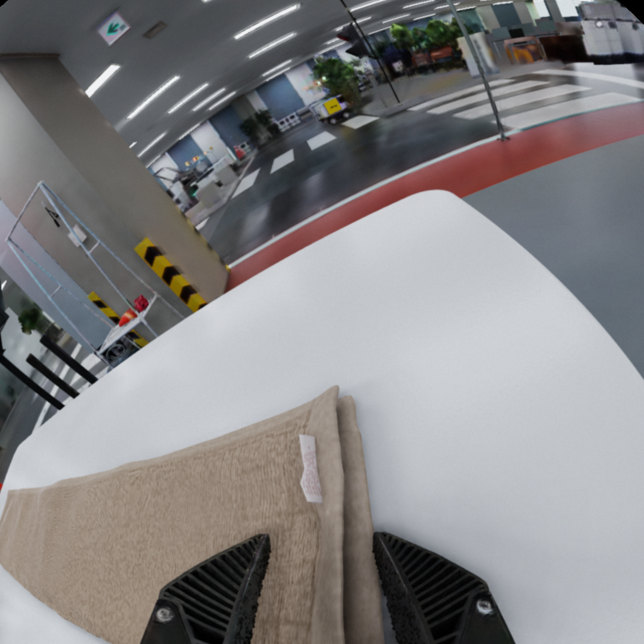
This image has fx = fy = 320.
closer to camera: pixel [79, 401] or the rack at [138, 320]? pixel [79, 401]
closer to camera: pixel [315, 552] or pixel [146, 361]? pixel [315, 552]
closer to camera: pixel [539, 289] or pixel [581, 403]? pixel [581, 403]
